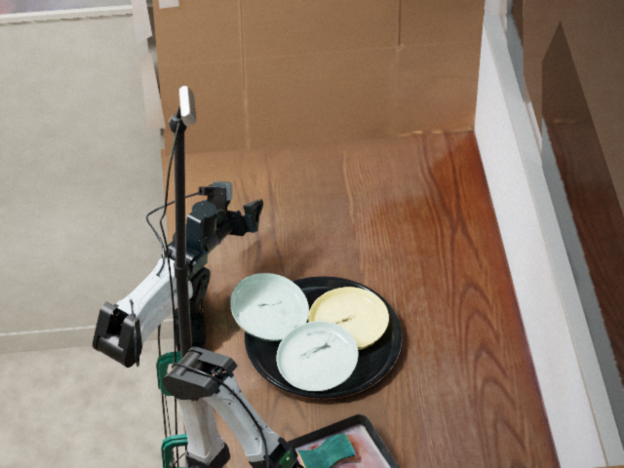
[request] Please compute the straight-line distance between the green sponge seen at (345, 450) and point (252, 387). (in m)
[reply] about 0.29 metres
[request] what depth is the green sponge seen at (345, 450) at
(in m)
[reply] about 3.94 metres
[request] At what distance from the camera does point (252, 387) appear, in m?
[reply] about 4.10 metres
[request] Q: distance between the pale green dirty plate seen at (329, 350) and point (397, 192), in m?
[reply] about 0.56 metres
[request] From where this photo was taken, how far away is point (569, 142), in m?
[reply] about 3.74 metres
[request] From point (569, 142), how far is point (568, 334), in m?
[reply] about 0.40 metres
